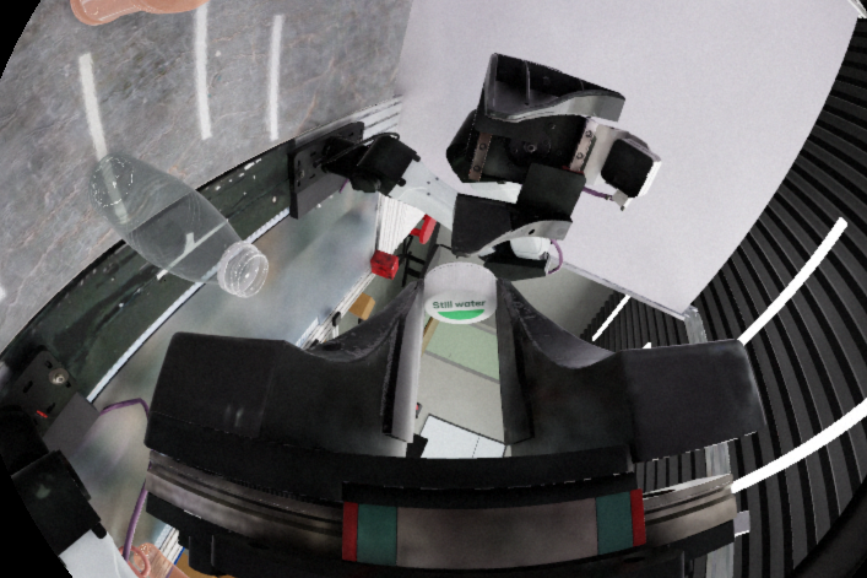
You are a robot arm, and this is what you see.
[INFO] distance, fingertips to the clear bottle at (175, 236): 0.171 m.
